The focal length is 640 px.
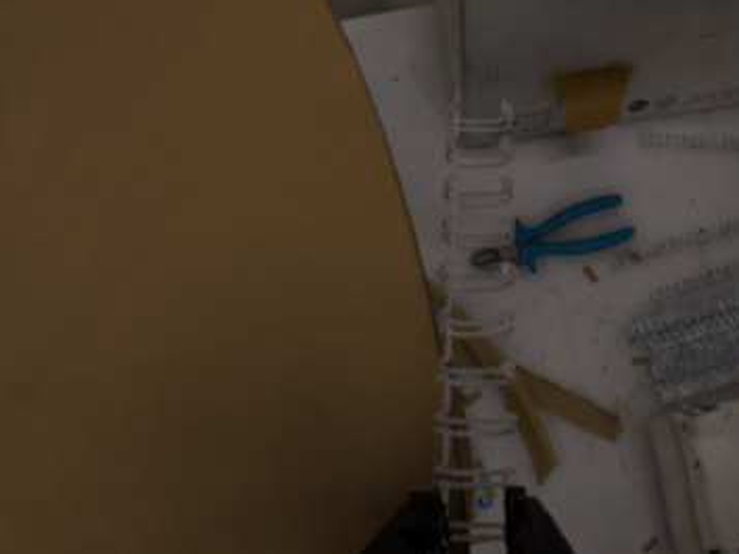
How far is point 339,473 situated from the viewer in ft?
0.342

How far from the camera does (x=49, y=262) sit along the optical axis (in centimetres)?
12.4

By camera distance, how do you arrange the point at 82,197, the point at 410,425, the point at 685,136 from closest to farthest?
the point at 410,425 → the point at 82,197 → the point at 685,136

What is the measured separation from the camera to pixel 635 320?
19.68 inches

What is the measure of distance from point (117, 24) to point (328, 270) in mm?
83

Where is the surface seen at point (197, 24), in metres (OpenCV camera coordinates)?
(-0.041, -0.055, 0.134)

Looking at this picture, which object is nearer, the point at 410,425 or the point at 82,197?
the point at 410,425

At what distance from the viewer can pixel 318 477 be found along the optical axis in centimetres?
10.5

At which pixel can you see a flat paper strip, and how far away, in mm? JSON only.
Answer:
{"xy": [545, 394], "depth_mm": 505}

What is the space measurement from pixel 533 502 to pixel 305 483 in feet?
0.132

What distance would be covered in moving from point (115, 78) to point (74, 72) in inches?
0.53

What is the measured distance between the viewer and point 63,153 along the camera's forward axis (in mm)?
130

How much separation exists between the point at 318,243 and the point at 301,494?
44 millimetres

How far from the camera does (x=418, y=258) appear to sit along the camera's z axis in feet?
0.366

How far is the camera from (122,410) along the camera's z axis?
11.3cm

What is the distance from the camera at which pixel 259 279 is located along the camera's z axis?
11.5cm

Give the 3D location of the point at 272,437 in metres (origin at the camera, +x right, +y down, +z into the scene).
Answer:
(-0.017, 0.027, 0.108)

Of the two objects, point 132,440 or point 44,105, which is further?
point 44,105
